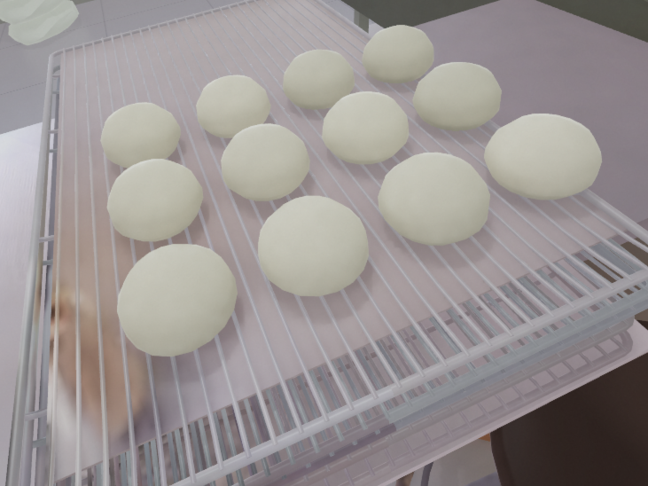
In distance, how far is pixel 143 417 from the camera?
21.3cm

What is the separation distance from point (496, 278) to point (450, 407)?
0.281 ft

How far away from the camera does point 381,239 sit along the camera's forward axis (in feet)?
0.93

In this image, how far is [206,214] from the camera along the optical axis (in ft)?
1.00

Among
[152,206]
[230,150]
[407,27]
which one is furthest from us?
[407,27]

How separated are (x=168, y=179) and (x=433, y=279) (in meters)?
0.20

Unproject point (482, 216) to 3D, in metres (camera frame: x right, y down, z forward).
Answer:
(0.099, -0.018, 0.262)

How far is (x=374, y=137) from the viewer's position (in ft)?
1.01

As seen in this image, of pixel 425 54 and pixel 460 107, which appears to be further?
pixel 425 54

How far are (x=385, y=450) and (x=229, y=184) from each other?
21.3cm

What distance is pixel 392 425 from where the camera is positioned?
23.3 centimetres

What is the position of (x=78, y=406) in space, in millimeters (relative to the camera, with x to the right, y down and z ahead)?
(-140, 93, 214)

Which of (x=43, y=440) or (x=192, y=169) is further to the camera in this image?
(x=192, y=169)

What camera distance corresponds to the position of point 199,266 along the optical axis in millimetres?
224

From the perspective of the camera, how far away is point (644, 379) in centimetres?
42.7

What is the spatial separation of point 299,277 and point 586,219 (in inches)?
8.07

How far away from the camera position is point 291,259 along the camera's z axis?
23.1cm
